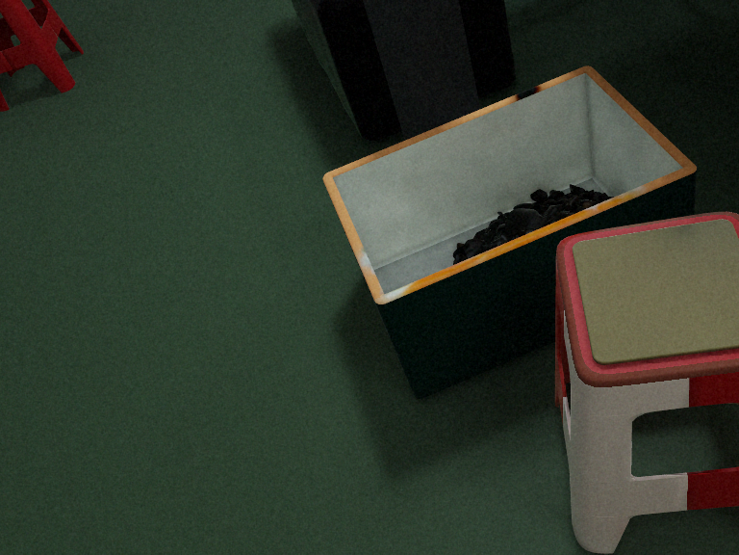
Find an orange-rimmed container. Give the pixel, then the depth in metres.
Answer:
(451,299), 1.413 metres

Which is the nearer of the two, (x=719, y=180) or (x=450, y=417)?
(x=450, y=417)

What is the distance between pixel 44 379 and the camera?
1946 millimetres

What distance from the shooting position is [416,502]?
1.45m

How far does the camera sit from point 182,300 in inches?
78.84

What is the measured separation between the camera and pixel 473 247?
1.75 meters

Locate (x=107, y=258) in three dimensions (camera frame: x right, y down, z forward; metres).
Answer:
(-0.742, -0.053, 2.204)

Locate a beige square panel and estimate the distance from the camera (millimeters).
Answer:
[649, 277], 1067 millimeters

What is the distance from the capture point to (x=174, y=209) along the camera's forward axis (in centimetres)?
227.4

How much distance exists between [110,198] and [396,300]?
136.3cm

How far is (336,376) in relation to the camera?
66.92 inches

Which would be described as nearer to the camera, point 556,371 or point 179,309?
point 556,371

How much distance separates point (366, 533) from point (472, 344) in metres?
0.41

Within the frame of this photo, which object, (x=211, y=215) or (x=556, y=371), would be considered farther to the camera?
(x=211, y=215)

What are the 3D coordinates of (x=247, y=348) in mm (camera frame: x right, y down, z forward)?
(-288, 168, 1828)

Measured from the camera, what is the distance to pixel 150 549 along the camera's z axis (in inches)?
60.61

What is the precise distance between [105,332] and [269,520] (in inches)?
30.14

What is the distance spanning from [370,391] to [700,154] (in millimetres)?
994

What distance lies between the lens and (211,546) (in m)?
1.51
